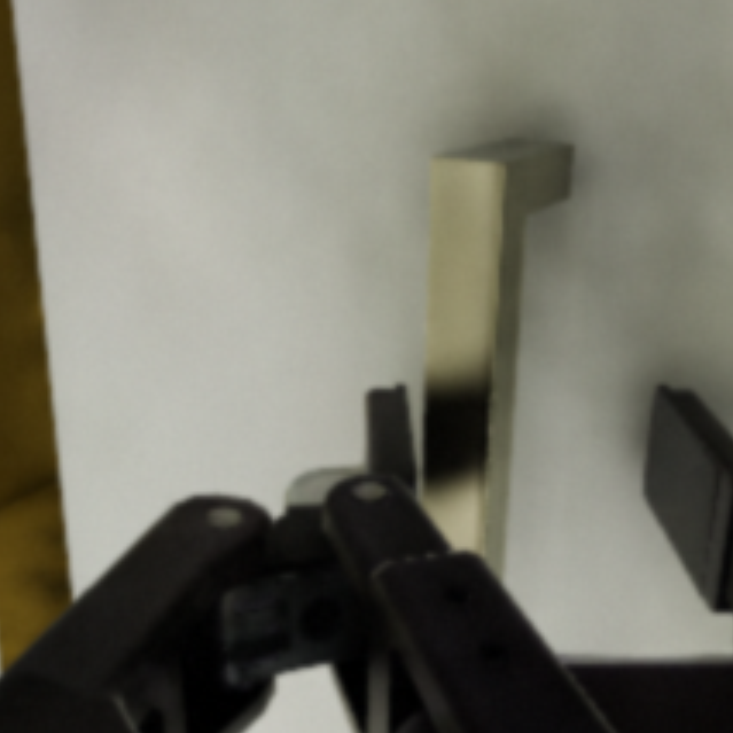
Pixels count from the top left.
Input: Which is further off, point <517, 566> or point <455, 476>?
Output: Point <517, 566>
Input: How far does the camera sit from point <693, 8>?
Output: 0.147 m
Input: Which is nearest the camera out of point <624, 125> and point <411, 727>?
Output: Point <411, 727>
